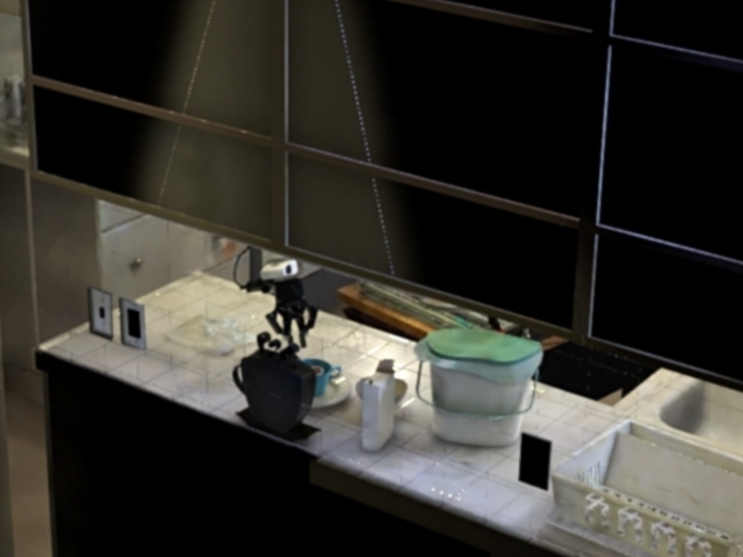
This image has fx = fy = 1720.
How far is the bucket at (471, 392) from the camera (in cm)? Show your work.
Physical size ≈ 27.4 cm
Endpoints: (464, 444), (481, 329)
Size in the image = √((481 - 464)² + (444 - 329)²) = 116 px
Depth = focal length × physical size / size in the image = 1720 × 27.4 / 116 = 406.3 cm
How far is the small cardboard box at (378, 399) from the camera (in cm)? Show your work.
Physical size ≈ 20.8 cm
Endpoints: (376, 452), (380, 361)
Size in the image = √((380 - 376)² + (452 - 361)²) = 91 px
Depth = focal length × physical size / size in the image = 1720 × 20.8 / 91 = 393.1 cm
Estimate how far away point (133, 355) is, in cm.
430.5
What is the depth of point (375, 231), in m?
3.590
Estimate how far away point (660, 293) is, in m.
3.259
